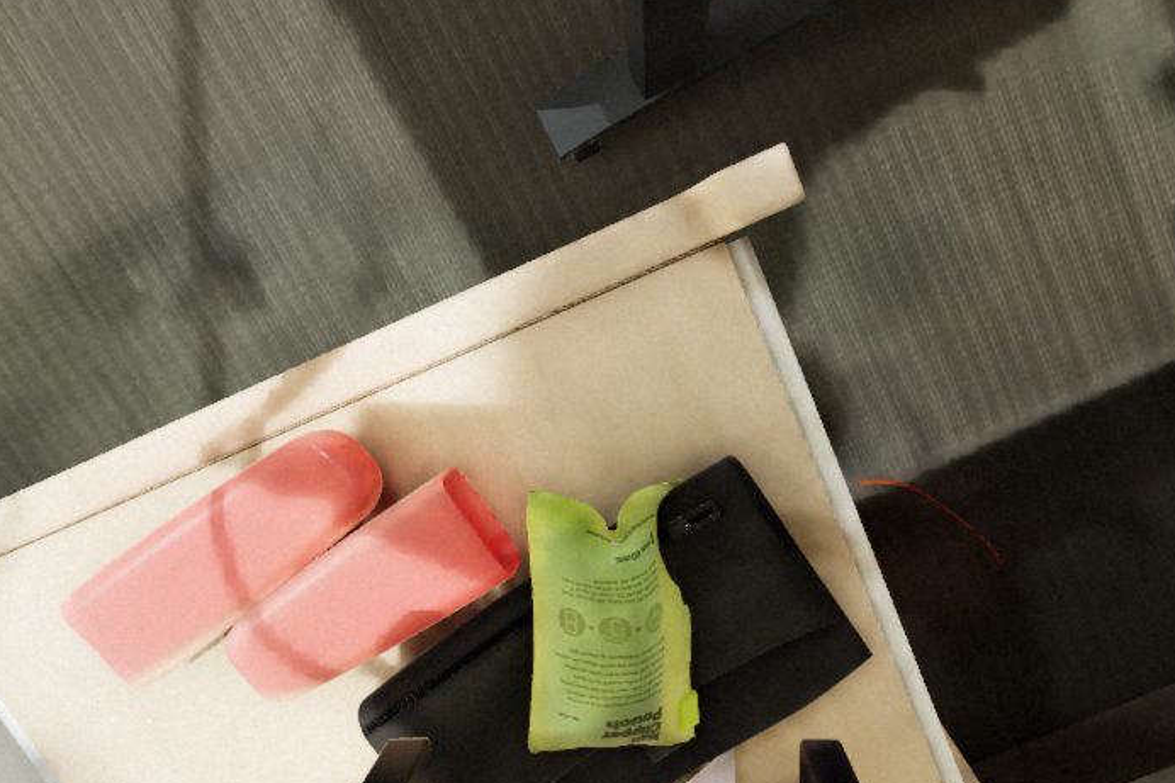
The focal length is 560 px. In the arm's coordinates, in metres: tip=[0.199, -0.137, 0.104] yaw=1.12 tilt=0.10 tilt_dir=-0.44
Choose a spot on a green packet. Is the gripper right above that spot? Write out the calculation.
Green packet: at (601, 590)
Going straight down, the gripper lands at: (626, 575)
Gap right in the image ≈ -0.008 m
Gap up in the image ≈ -0.005 m
Image right, in the arm's axes = (cos(yaw), sin(yaw)) = (cos(1.12), sin(1.12)) = (0.436, 0.900)
Image up, in the arm's axes = (-sin(yaw), cos(yaw)) = (-0.900, 0.436)
Move = gap right * image right + gap up * image up = -0.008 * (0.436, 0.900) + (-0.005) * (-0.900, 0.436) = (0.001, -0.009) m
New position = tip + move = (0.199, -0.137) + (0.001, -0.009) = (0.200, -0.146) m
Distance to move = sqrt(0.001^2 + (-0.009)^2) = 0.009 m
Lined up (within 0.02 m)? 0.009 < 0.02, so yes
